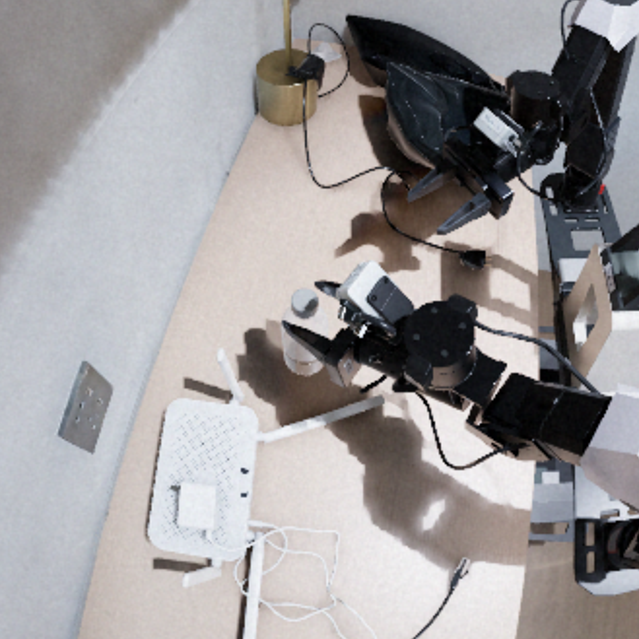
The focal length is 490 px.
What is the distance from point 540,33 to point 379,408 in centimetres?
85.3

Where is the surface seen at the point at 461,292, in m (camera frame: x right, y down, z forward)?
(0.220, -0.040, 0.738)

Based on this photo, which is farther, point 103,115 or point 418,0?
point 418,0

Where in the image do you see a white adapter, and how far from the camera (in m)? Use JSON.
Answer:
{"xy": [202, 498], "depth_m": 0.540}

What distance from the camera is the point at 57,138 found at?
1.145ft

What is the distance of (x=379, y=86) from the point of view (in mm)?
941

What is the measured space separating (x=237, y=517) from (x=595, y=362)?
516mm

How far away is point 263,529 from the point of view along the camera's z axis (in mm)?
588

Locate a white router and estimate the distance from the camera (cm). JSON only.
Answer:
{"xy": [234, 432], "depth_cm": 60.4}

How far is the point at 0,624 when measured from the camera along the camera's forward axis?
351 mm

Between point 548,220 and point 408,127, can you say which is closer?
point 408,127

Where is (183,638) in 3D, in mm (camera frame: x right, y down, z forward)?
(-175, 409, 521)

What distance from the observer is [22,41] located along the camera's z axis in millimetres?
265

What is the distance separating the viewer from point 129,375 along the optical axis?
610mm

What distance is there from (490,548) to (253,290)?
50.0cm

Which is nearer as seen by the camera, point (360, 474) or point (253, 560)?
point (253, 560)

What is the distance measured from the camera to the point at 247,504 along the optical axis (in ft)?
1.860

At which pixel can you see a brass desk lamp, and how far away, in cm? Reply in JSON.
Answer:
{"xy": [286, 70], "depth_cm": 80.7}

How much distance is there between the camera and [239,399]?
633 millimetres

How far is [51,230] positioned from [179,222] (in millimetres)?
303
